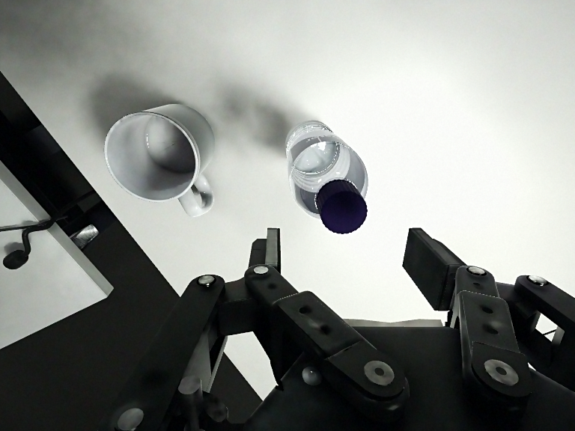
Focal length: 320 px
Determine whether the spot at pixel (18, 126) is positioned at a distance of less than 200 centimeters from the camera. (yes/no)
Yes

Between the clear water bottle at pixel (326, 151) and the mug at pixel (173, 156), which is nearer the lens?
The clear water bottle

Say whether the spot at pixel (182, 191) is located less than 60 centimeters from the camera that shot this. (yes/no)
Yes

For my depth test, please say which of the spot at pixel (438, 289) and the spot at pixel (444, 417) is the farther object.
The spot at pixel (438, 289)

How far away from the viewer does the spot at pixel (178, 381) sit in cm?
7.3 centimeters

what depth is the spot at pixel (299, 390) at
Measure in cm.
7.1 centimeters

